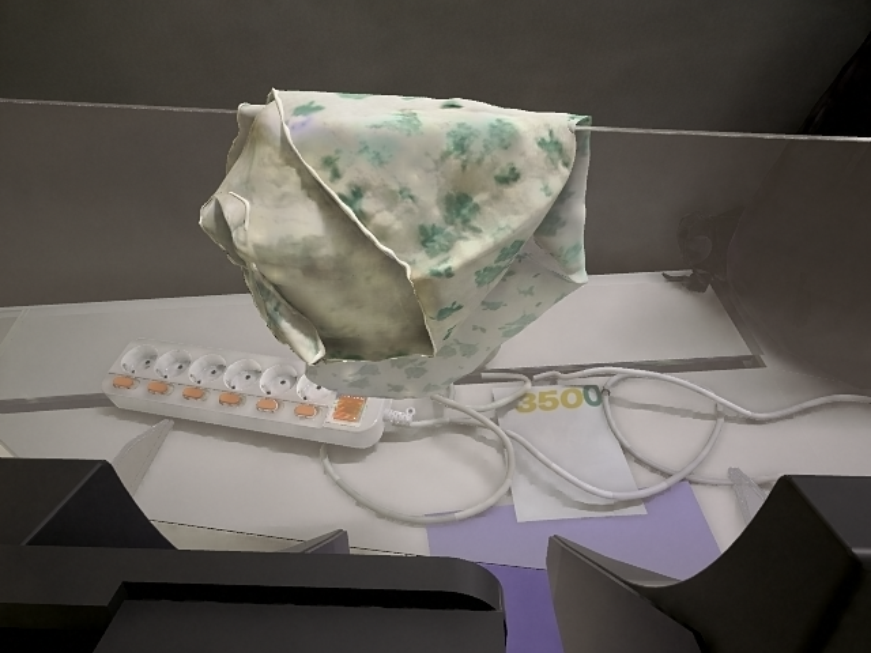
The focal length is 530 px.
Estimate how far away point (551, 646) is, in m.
0.43
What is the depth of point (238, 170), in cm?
20.7
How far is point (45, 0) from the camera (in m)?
0.48
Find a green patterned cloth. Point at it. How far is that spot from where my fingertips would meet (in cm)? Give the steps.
Where the fingertips would meet: pixel (447, 544), depth ≈ 15.7 cm
Green patterned cloth: pixel (330, 250), depth ≈ 20.4 cm
Forward = object depth - fingertip depth = 20.4 - 15.7 = 4.7 cm
Right of the fingertips ≈ -4.4 cm
Down from the fingertips ≈ -9.4 cm
Straight-line distance = √(forward² + right² + down²) = √(4.7² + (-4.4)² + (-9.4)²) = 11.4 cm
